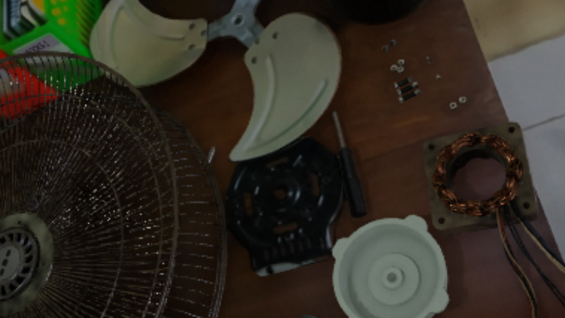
the copper wound square stator at (446, 212) camera distance: 29 inches.
the metal fan guard at (3, 221) depth from viewpoint: 35 inches.
which farther the spot at pixel (33, 239) or the spot at pixel (503, 200): The spot at pixel (33, 239).
the spot at pixel (439, 224) distance to camera: 28 inches.
farther of the spot at pixel (295, 82) and the spot at pixel (30, 64): The spot at pixel (30, 64).
farther of the spot at pixel (331, 193) and the spot at pixel (498, 221): The spot at pixel (331, 193).
